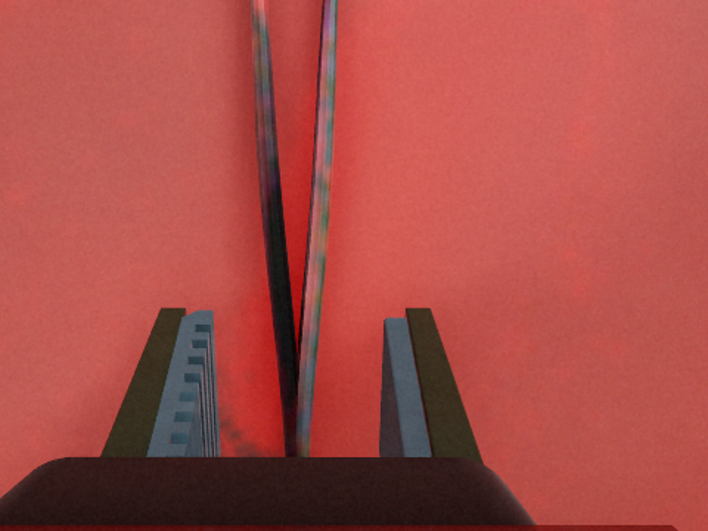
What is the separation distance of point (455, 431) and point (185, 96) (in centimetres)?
7.7

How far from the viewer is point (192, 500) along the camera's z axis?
0.037 meters

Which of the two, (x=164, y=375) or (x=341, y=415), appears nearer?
(x=164, y=375)

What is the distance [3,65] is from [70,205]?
0.025 meters

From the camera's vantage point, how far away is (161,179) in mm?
154

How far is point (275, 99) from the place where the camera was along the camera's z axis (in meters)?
0.154

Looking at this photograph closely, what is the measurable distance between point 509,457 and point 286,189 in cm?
5.8

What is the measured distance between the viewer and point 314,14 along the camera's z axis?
15.3 cm

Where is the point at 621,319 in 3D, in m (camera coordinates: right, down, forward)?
(0.044, 0.009, 0.159)

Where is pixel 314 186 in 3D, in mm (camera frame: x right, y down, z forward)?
(-6, -12, 146)

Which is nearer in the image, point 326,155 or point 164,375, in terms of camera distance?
point 164,375

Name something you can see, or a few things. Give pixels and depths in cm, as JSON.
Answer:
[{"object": "tweezers", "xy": [275, 245], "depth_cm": 14.6}]

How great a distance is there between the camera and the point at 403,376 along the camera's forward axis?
115 millimetres

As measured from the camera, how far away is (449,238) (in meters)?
0.156

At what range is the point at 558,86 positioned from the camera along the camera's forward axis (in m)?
0.156

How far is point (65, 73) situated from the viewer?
0.152 metres
